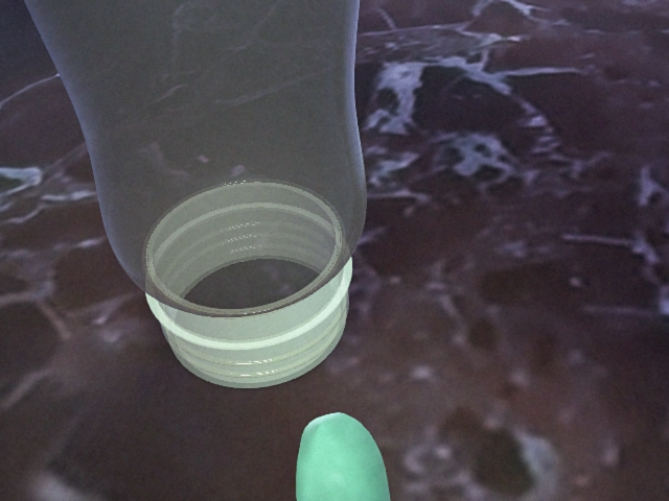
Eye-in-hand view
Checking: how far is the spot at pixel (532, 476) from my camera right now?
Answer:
167 millimeters
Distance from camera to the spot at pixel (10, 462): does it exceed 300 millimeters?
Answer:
No
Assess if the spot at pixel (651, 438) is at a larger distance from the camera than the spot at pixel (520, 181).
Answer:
No
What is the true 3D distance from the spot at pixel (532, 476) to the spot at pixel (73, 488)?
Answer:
102 millimeters
